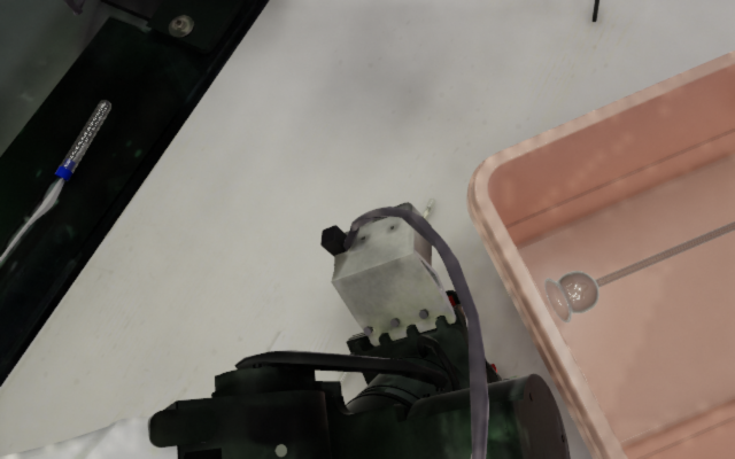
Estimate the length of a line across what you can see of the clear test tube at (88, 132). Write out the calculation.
Physical size ~ 7.3 cm
Edge pixels: (67, 168), (107, 101)
Apparent size = sqrt((107 - 67)**2 + (168 - 101)**2) = 78 px
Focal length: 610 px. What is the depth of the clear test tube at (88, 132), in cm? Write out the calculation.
Depth = focal length * physical size / apparent size = 610 * 7.3 / 78 = 57.1 cm
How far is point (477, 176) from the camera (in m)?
0.357
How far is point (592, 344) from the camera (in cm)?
45.4
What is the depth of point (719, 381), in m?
0.436
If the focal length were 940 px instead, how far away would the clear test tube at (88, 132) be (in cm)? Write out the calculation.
Depth = focal length * physical size / apparent size = 940 * 7.3 / 78 = 88.0 cm
